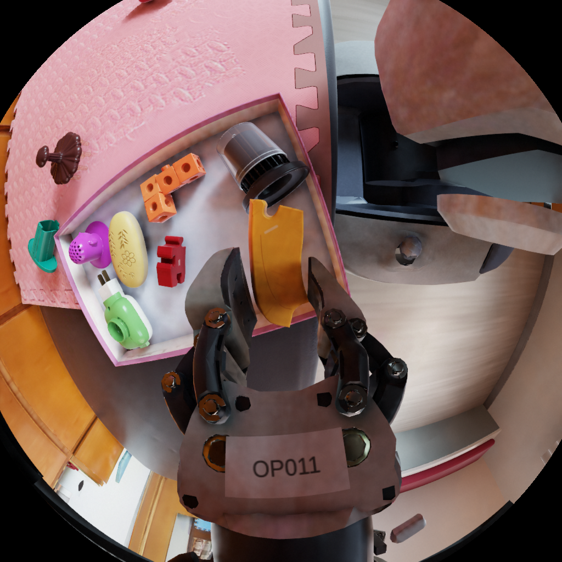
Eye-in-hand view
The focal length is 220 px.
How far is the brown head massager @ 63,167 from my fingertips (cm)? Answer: roughly 27.3 cm
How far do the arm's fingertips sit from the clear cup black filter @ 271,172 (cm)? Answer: Approximately 5.8 cm.
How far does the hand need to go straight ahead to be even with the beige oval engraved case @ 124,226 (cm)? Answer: 6.4 cm or so.
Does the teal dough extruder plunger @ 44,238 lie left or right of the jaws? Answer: Confirmed: left.
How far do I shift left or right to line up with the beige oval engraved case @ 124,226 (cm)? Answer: Should be 14.4 cm to the left.
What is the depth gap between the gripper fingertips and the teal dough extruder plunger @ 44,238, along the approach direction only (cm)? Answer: 7.3 cm forward.
